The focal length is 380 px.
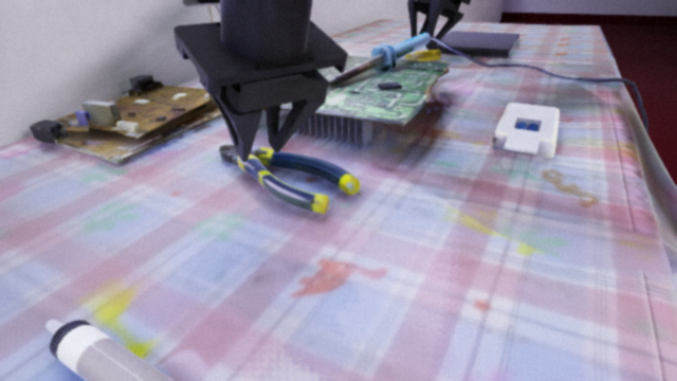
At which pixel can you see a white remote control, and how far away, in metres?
(525, 131), 0.383 metres

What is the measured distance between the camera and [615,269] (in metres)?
0.23

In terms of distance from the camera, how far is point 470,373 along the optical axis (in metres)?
0.18

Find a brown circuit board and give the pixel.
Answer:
[131, 120]

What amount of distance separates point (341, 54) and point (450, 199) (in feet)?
0.48

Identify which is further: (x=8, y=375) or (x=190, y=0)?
(x=190, y=0)

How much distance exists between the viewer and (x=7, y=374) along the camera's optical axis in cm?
19.2

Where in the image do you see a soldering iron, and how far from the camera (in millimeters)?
[389, 58], 494 millimeters

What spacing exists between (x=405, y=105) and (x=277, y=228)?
0.19m

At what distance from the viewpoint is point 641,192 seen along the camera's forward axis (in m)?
0.32

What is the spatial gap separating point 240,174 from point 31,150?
10.08 inches

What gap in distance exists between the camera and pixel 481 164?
0.37 m

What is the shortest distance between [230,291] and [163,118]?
0.916 ft

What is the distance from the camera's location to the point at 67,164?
39.5cm

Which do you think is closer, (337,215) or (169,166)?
(337,215)

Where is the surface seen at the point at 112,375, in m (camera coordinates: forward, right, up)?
(0.166, -0.098, -0.080)

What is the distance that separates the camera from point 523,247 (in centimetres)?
26.2

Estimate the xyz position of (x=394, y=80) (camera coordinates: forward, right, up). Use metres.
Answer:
(0.471, 0.068, 0.135)

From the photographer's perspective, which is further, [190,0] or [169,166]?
[169,166]

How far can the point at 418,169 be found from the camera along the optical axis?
14.54 inches
